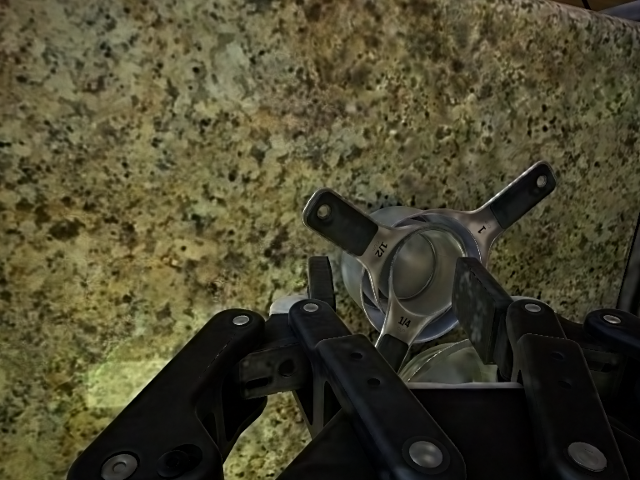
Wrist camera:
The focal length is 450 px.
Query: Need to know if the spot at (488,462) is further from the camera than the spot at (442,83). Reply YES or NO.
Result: NO
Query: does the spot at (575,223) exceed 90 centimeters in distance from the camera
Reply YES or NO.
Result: NO
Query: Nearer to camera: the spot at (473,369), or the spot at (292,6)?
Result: the spot at (292,6)
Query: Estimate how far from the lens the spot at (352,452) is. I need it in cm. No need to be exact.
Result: 8 centimeters
